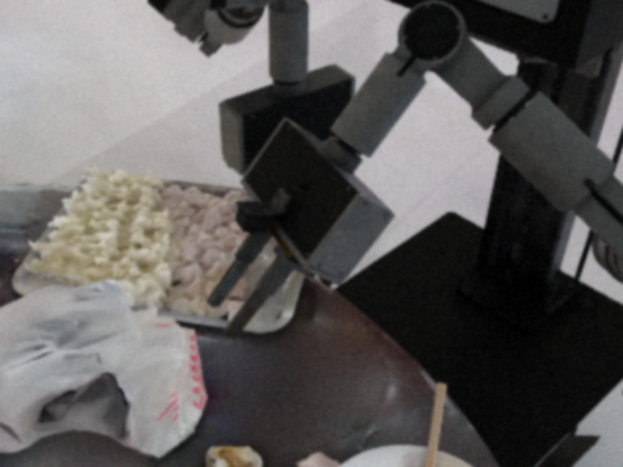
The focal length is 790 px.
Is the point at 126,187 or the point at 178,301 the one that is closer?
the point at 178,301

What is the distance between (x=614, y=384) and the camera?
55.31 inches

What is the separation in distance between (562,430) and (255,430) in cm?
70.6

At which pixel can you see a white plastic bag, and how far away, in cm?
(123,392), 74.4 cm

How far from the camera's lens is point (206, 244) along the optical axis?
1018mm

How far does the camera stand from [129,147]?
2.564m

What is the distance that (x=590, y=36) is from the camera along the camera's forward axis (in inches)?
35.98

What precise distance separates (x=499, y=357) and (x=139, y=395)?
2.832 feet

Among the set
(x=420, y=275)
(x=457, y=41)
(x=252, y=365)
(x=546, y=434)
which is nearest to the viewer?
(x=457, y=41)

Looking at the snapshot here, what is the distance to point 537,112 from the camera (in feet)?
2.249

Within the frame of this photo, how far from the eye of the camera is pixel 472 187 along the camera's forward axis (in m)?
2.413

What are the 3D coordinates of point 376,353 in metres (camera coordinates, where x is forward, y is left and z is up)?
(0.898, -0.073, -0.135)

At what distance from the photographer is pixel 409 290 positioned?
5.174 feet

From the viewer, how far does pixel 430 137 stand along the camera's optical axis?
8.612 feet

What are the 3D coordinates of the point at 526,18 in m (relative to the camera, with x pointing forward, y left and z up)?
(0.938, -0.245, 0.247)

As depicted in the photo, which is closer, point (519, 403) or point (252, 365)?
point (252, 365)

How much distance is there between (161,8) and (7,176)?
5.178 ft

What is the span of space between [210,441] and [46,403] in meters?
0.169
